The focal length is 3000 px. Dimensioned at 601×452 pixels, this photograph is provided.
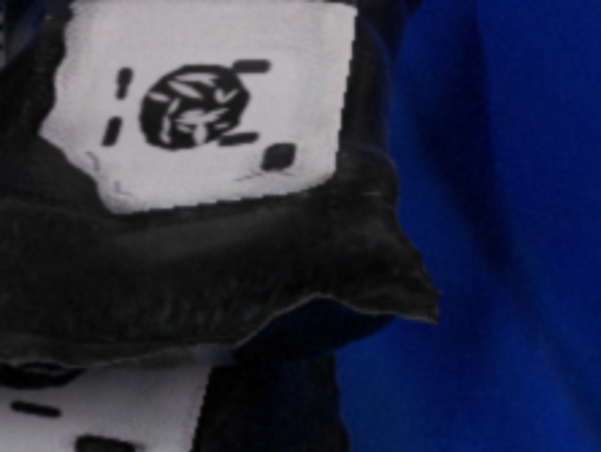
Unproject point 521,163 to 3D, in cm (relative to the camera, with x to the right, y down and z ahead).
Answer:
(4.1, -1.2, 56.5)

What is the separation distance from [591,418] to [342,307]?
88 millimetres

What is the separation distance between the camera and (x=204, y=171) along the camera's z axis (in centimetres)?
48.5

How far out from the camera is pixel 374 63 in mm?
511

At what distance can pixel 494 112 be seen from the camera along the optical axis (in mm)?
574

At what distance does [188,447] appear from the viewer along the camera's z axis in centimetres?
47.6

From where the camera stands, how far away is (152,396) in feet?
1.584

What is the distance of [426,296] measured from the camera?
1.547ft

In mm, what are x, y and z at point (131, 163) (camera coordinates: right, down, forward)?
(-28, -10, 492)

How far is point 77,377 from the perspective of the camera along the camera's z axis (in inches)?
19.05

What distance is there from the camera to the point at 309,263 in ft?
1.544

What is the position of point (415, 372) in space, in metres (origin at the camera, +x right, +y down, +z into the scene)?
(0.021, 0.027, 0.549)

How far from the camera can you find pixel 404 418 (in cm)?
54.0
